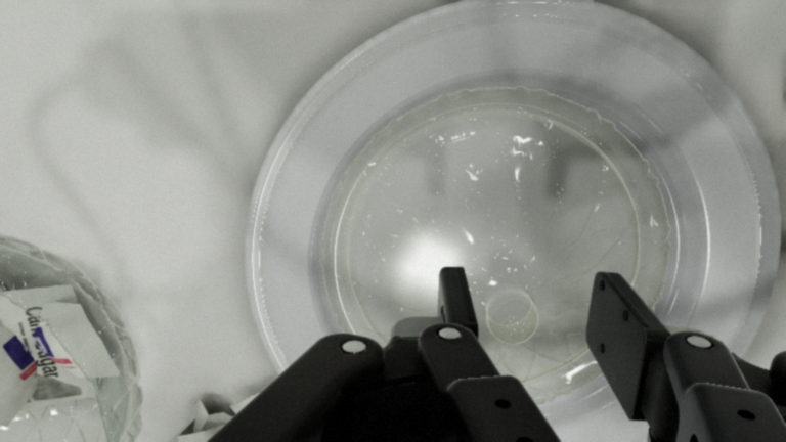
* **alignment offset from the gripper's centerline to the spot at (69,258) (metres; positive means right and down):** -0.163, 0.013
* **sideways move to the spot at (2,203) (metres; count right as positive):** -0.185
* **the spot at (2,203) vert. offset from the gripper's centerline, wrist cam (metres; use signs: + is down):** -0.009
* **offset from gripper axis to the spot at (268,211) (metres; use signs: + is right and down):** -0.081, -0.010
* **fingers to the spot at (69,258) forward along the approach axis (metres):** 0.060
